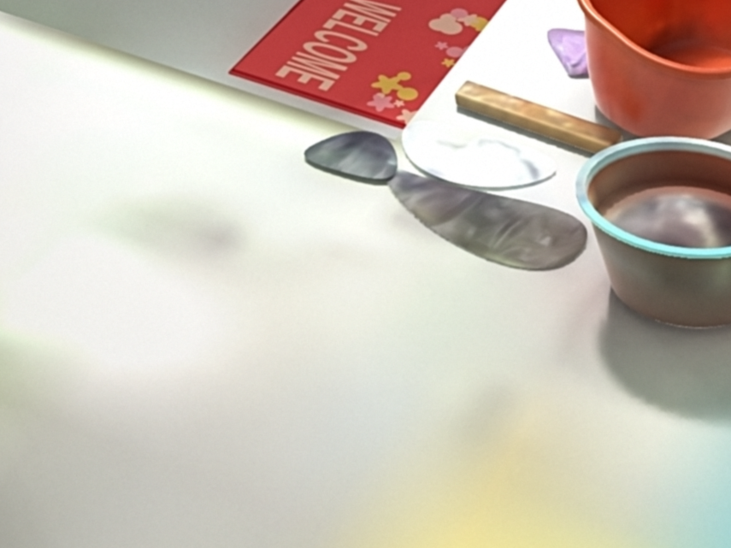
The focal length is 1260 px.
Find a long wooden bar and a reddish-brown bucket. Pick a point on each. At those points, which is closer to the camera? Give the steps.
Long wooden bar: pixel (577, 138), depth ≈ 128.6 cm
Reddish-brown bucket: pixel (650, 203), depth ≈ 111.8 cm
Comparison: 111.8 < 128.6
Answer: reddish-brown bucket
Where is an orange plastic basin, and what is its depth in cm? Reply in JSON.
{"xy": [717, 39], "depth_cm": 144.3}
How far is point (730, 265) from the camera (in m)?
1.057
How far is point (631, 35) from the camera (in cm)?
139.4
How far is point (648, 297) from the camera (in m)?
1.097
